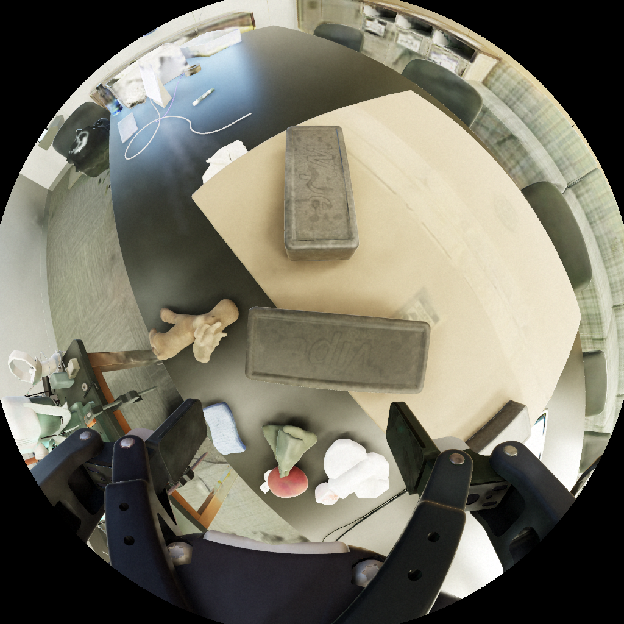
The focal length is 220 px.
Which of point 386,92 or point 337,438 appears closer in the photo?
point 337,438

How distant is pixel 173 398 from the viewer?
1.14m

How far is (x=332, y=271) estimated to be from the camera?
0.567 feet

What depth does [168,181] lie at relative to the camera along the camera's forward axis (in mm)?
461

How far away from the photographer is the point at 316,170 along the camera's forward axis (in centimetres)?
14.8

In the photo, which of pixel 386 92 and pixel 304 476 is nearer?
pixel 304 476

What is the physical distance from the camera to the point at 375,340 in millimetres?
139

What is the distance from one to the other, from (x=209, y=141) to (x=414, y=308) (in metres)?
0.69

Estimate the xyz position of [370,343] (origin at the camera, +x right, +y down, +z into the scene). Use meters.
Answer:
(0.037, 0.021, 0.139)

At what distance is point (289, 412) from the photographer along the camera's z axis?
16.59 inches

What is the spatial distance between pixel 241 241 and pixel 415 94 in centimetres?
34.5

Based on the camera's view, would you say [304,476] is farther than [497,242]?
Yes

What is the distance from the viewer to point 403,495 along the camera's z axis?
1.320ft

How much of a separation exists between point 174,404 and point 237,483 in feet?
2.14

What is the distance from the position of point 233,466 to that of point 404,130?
2.239 ft

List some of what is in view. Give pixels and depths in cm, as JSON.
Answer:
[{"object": "dark block", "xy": [337, 337], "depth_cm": 14.1}, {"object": "plush turnip", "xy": [291, 437], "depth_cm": 37.4}, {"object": "light blue kitchen sponge", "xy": [221, 419], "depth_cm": 40.0}, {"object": "brown plush animal", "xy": [170, 340], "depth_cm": 35.7}]

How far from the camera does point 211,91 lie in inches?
18.89

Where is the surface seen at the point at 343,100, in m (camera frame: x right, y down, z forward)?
(0.102, -0.675, 0.479)
